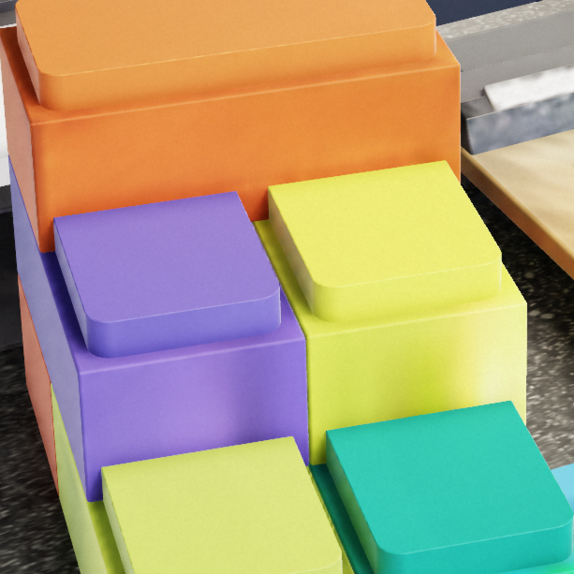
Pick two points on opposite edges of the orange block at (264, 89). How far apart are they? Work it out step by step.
Real span ≈ 20.5 cm
Opposite edges: (5, 128), (457, 61)
Span in the image = √((457 − 5)² + (128 − 61)²) = 457 px
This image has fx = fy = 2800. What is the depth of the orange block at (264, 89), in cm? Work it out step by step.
Depth = focal length × real span ÷ span in the image = 2800 × 20.5 ÷ 457 = 125.6 cm
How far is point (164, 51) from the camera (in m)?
1.232
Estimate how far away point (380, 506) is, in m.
1.147
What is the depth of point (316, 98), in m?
1.241
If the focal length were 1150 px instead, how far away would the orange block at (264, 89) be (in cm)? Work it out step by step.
Depth = focal length × real span ÷ span in the image = 1150 × 20.5 ÷ 457 = 51.6 cm
